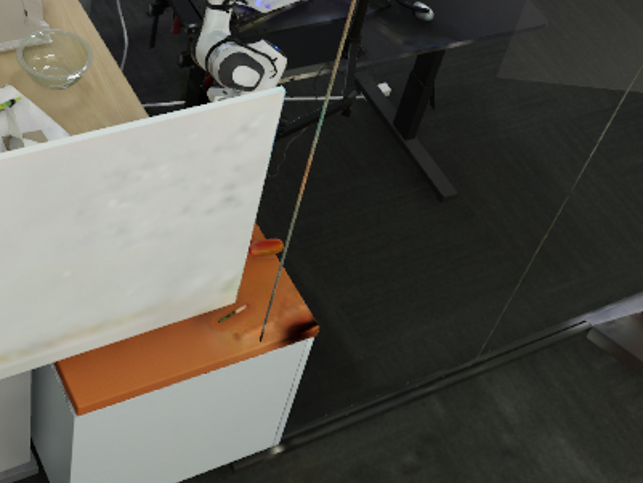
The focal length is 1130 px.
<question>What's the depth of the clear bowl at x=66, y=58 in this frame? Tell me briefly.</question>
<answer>The camera is 2.71 m from the clear bowl at x=66, y=58.</answer>
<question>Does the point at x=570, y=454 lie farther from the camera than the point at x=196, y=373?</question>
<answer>yes</answer>
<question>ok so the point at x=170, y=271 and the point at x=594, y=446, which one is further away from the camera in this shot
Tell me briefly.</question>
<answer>The point at x=594, y=446 lies farther out.</answer>
